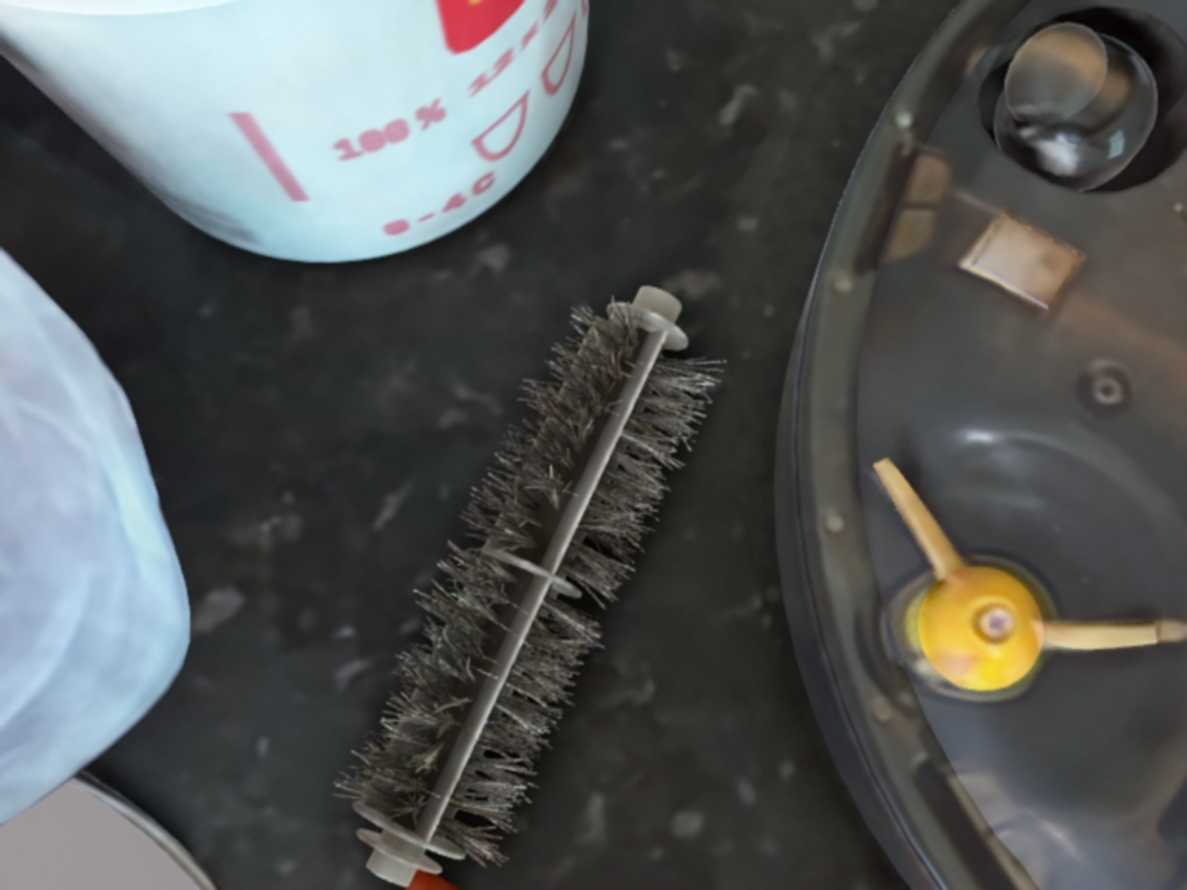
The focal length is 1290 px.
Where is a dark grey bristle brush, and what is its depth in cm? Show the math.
Pixel: (414, 768)
Edge pixels: (389, 880), (662, 290)
Apparent size = sqrt((662 - 389)^2 + (880 - 290)^2) = 650 px
Real size: about 17.2 cm
Depth = focal length * real size / apparent size = 1290 * 17.2 / 650 = 34.1 cm
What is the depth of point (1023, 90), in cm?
29.2
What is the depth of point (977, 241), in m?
0.29
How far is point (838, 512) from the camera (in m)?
0.29
